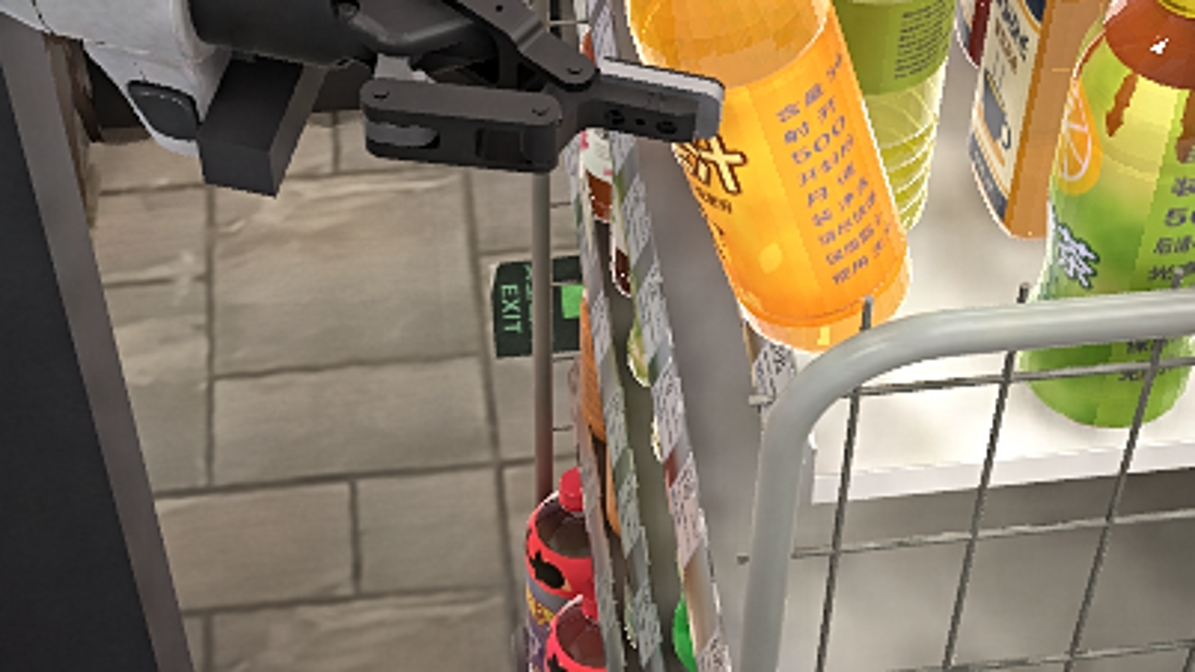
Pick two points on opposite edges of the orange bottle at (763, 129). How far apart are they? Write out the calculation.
True size ≈ 6.2 cm
Edge pixels: (680, 160), (861, 94)
Apparent size = √((861 - 680)² + (160 - 94)²) = 193 px
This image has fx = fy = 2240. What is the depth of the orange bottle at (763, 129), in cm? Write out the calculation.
Depth = focal length × true size / apparent size = 2240 × 6.2 / 193 = 72.0 cm
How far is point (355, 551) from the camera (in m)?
2.296
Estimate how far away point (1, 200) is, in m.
1.490
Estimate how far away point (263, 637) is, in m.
2.222
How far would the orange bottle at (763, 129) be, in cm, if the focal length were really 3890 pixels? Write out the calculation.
Depth = focal length × true size / apparent size = 3890 × 6.2 / 193 = 125.0 cm
